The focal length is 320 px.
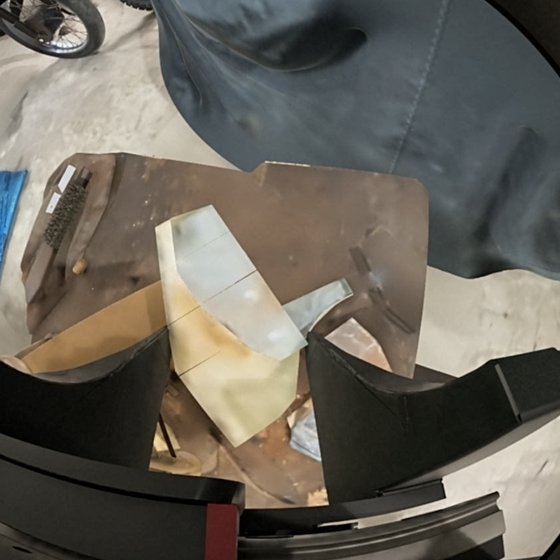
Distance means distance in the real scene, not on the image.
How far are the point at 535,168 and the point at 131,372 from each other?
446mm

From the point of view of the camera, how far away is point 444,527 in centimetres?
2.6

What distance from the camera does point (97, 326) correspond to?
0.611 ft

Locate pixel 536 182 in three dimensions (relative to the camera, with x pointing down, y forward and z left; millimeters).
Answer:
(-117, 292, -326)

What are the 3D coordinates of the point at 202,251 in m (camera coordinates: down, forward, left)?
(-0.013, 0.143, 0.036)

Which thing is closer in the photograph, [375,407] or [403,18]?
[375,407]

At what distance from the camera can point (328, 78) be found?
359 millimetres

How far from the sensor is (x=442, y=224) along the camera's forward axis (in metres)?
0.546

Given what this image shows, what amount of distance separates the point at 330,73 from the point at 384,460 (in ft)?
1.411

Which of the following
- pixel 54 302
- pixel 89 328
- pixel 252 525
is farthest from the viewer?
pixel 54 302

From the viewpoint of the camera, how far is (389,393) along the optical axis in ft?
0.214

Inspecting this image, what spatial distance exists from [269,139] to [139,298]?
1.725 feet

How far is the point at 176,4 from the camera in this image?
415 millimetres

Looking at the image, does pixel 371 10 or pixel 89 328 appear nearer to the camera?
pixel 89 328

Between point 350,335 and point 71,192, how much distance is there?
360mm

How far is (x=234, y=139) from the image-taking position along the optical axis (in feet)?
2.275

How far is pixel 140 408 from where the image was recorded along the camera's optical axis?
9.8 cm
